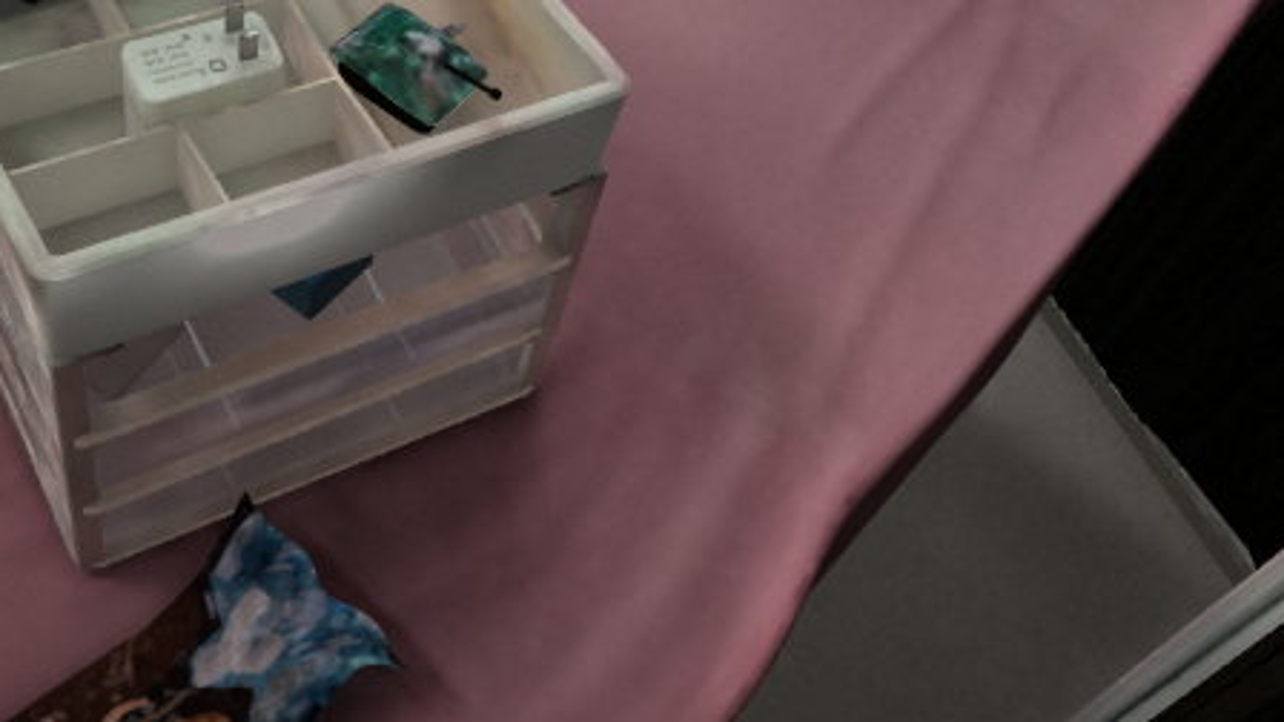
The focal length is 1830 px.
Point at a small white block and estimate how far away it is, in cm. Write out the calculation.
Position in the image: (161, 84)
Opposite edges: (123, 88), (274, 42)
Apparent span = sqrt((274 - 123)**2 + (88 - 42)**2) = 158 px
Actual span ~ 5.2 cm
Distance = focal length * actual span / apparent span = 1830 * 5.2 / 158 = 60.2 cm
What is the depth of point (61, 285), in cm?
56.9
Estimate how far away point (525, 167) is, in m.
0.677
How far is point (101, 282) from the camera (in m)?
0.581
